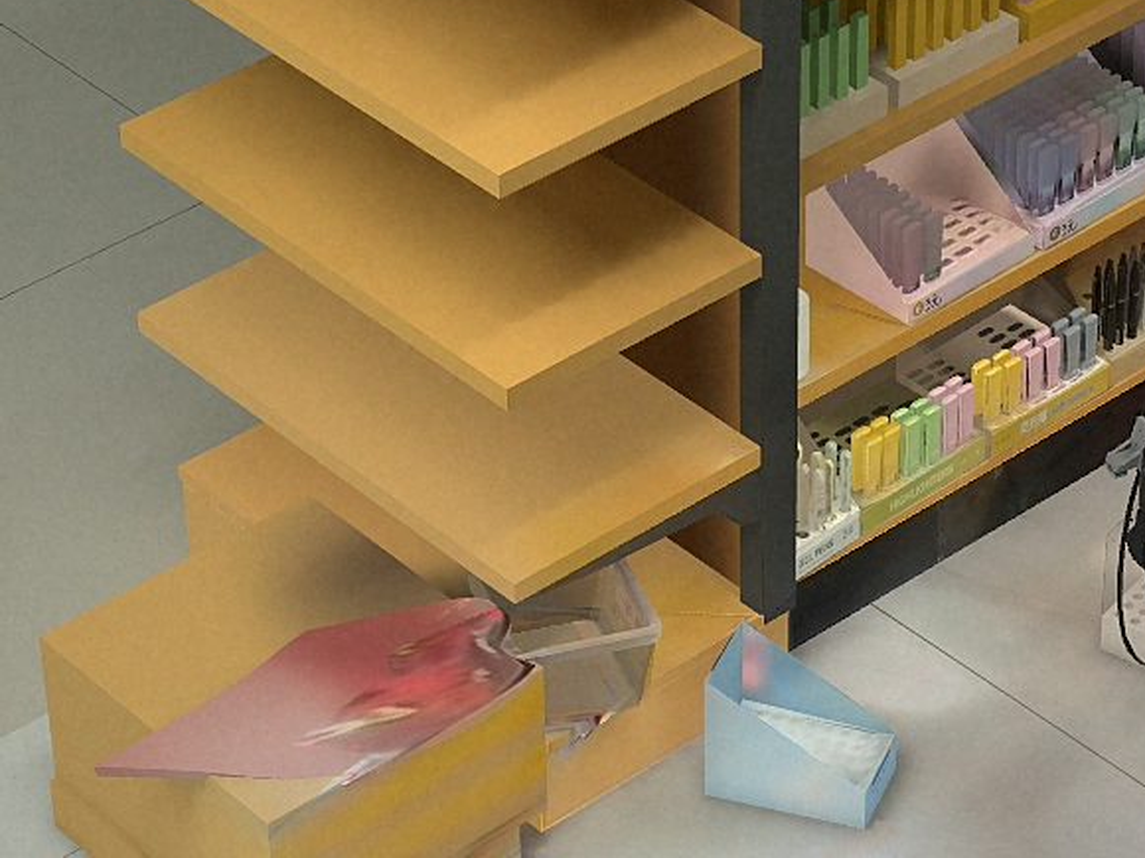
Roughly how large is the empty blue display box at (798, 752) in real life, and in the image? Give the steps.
True size: about 20.0 cm
Edges: (705, 694), (878, 803)
Size in the image = sqrt((878 - 705)^2 + (803 - 694)^2) = 204 px
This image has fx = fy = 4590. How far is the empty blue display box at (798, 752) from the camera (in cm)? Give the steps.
Depth = focal length * true size / size in the image = 4590 * 20.0 / 204 = 450.0 cm
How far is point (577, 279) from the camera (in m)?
4.13
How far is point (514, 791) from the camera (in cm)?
423.5
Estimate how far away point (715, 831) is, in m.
4.34
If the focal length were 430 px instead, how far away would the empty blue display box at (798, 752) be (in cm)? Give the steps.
Depth = focal length * true size / size in the image = 430 * 20.0 / 204 = 42.2 cm
